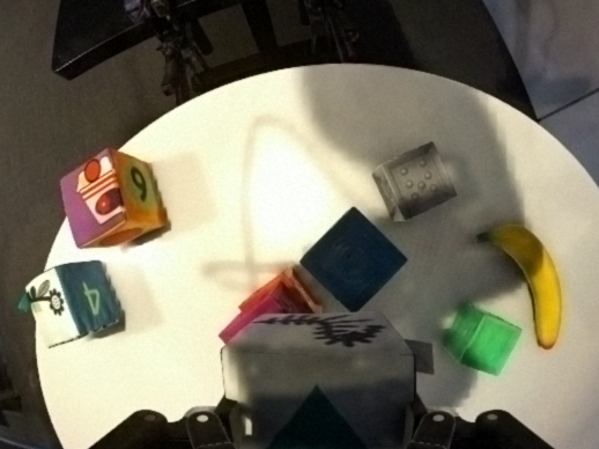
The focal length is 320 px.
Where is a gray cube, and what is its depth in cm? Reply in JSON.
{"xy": [401, 185], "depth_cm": 27.3}
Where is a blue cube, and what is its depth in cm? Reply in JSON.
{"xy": [341, 263], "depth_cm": 21.7}
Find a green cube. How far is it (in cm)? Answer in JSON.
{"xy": [493, 338], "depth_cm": 26.5}
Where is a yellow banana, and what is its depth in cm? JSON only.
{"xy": [534, 265], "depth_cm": 28.4}
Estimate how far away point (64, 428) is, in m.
0.32
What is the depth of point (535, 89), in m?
0.99
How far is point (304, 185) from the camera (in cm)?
32.6
